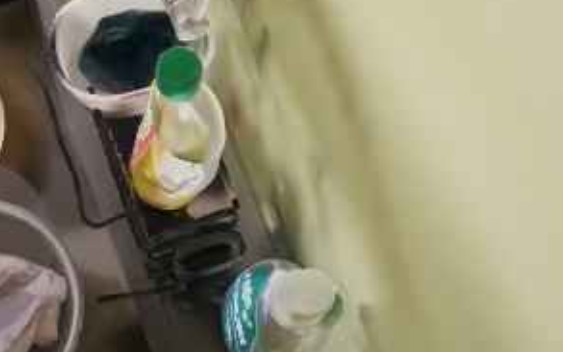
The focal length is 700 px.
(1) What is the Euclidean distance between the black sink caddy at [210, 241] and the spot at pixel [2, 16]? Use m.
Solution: Between the black sink caddy at [210, 241] and the spot at pixel [2, 16], the distance is 0.528 m.
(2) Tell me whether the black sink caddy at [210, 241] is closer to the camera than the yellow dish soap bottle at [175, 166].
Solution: No
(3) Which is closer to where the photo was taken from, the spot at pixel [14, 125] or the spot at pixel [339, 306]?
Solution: Comparing the spot at pixel [14, 125] and the spot at pixel [339, 306], the smaller distance from the camera belongs to the spot at pixel [339, 306].
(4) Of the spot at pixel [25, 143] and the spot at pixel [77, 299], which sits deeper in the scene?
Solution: Between the spot at pixel [77, 299] and the spot at pixel [25, 143], the one that lies farther from the camera is the spot at pixel [25, 143].
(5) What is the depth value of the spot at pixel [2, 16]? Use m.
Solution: The camera's distance to the spot at pixel [2, 16] comes out to 0.983 m.
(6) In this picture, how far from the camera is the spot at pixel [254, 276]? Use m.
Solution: The estimated depth of the spot at pixel [254, 276] from the camera is 0.611 m.
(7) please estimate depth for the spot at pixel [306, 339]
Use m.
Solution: The estimated depth of the spot at pixel [306, 339] from the camera is 0.539 m.
